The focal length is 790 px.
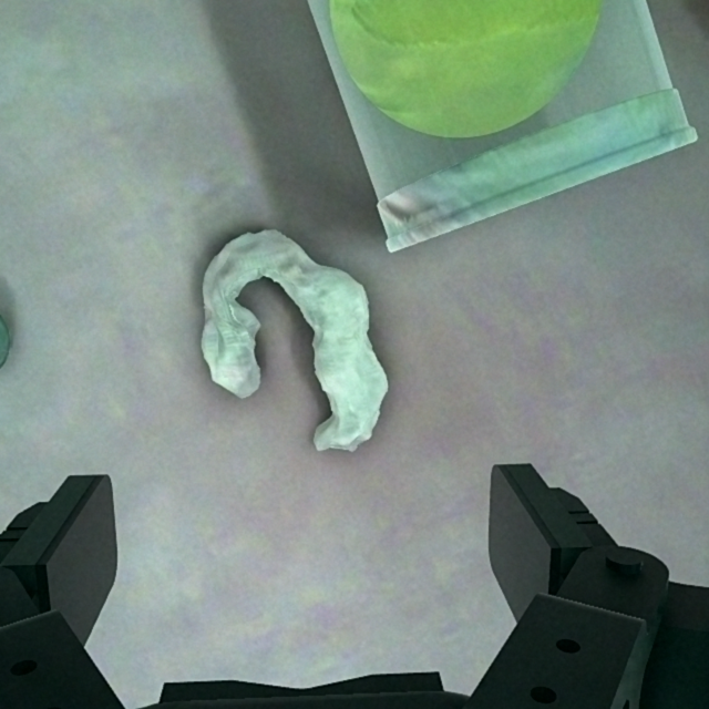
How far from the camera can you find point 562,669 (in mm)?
79

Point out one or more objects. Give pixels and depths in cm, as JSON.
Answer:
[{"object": "crumpled white scrap", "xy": [346, 357], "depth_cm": 21.6}]

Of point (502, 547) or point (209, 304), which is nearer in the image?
point (502, 547)

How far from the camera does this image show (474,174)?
0.161 meters

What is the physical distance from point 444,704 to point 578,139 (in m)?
0.113

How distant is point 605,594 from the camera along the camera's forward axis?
10.2 cm

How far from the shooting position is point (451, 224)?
16.6 centimetres

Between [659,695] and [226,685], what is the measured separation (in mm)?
59

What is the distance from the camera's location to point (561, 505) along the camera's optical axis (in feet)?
0.430

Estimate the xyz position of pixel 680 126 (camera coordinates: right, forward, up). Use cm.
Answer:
(6.9, 16.8, 4.8)

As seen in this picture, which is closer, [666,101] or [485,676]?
[485,676]

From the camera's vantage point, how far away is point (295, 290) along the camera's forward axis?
0.216 meters

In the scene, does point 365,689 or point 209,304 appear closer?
point 365,689

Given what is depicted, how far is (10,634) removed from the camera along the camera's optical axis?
0.280 feet

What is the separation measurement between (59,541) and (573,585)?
7.5 centimetres

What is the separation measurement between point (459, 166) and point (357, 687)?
0.355ft

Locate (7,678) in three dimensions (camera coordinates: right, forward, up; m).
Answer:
(-0.034, 0.078, -0.032)

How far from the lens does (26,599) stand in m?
0.101
